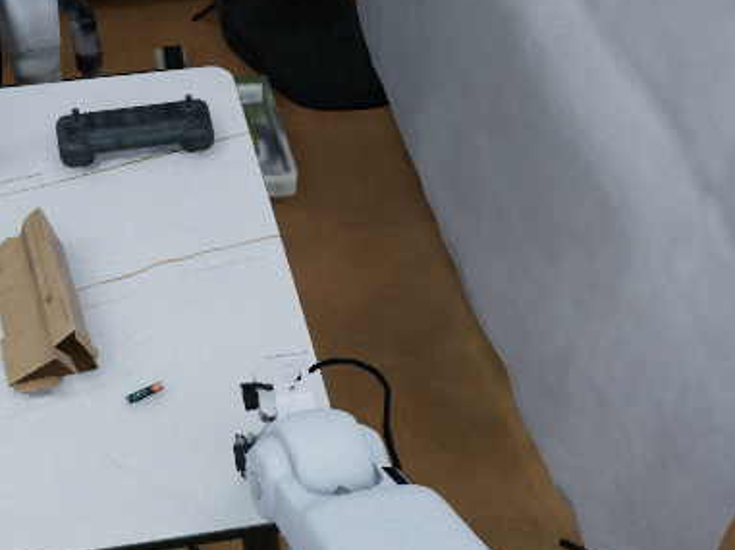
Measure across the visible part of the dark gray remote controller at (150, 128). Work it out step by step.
Real size ≈ 20.9 cm
Edges: (57, 140), (212, 121)
Apparent size = √((212 − 57)² + (140 − 121)²) = 156 px
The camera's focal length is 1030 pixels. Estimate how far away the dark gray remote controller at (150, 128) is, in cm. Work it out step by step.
Depth = focal length × real size ÷ apparent size = 1030 × 20.9 ÷ 156 = 138.0 cm
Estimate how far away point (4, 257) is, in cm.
124.8
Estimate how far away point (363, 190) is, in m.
2.488
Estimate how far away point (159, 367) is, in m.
1.187
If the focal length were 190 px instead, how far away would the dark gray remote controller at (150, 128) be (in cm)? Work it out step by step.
Depth = focal length × real size ÷ apparent size = 190 × 20.9 ÷ 156 = 25.5 cm
